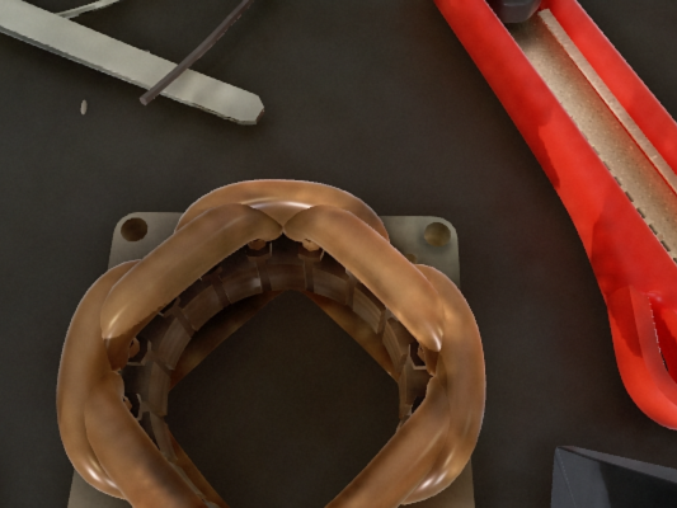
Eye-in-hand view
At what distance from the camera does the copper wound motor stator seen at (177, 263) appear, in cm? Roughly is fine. 11 cm.
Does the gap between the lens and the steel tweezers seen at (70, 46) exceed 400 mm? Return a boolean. False
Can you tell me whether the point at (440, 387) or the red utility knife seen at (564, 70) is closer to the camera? The point at (440, 387).
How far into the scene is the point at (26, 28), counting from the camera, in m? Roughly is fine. 0.17 m.
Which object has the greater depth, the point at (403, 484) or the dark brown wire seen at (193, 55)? The dark brown wire seen at (193, 55).
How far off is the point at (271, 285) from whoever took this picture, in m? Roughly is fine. 0.13 m.
